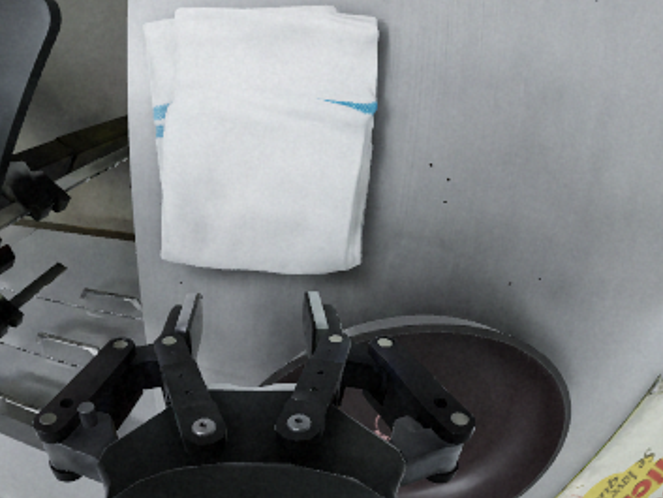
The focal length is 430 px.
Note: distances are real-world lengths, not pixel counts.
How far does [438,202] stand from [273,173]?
0.410 feet

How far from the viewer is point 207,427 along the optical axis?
4.15 inches

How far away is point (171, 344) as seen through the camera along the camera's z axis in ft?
0.502

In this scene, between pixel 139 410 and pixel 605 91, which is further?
pixel 139 410

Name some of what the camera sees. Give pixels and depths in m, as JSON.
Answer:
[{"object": "white cloth", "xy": [262, 164], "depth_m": 0.282}]

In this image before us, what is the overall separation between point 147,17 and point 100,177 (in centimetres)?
119.3

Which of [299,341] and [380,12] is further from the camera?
[299,341]

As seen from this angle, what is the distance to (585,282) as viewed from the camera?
342 mm

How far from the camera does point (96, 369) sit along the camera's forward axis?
13.0 cm

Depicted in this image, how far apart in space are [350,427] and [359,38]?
22.4 cm

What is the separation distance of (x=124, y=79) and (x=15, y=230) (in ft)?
2.177

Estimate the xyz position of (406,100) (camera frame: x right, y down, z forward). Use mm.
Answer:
(55, -102, 286)

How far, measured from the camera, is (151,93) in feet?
0.937

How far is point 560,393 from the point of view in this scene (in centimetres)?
32.1

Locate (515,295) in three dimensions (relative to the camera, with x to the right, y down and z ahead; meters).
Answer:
(0.159, 0.041, 0.348)

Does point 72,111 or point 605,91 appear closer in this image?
point 605,91

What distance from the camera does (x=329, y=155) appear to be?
27.9 cm

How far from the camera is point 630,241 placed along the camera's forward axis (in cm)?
32.5
